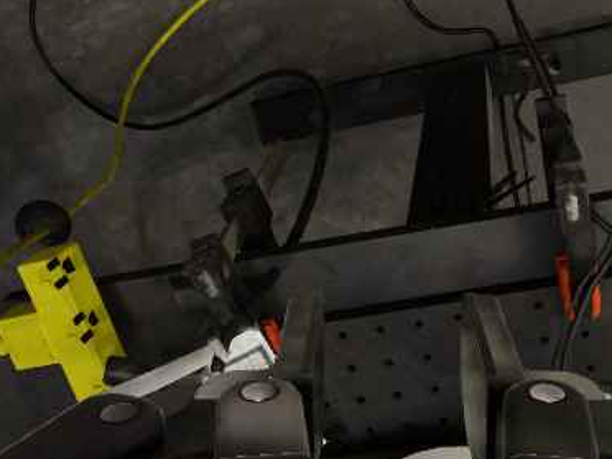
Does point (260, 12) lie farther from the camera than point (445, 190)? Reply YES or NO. YES
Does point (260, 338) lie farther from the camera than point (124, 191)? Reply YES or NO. NO
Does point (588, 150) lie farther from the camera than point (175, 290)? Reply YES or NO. YES
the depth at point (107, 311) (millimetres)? 641 mm
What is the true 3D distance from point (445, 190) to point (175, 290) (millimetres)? 318 mm
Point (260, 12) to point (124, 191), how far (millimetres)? 378 mm
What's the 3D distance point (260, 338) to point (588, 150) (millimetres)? 904 mm
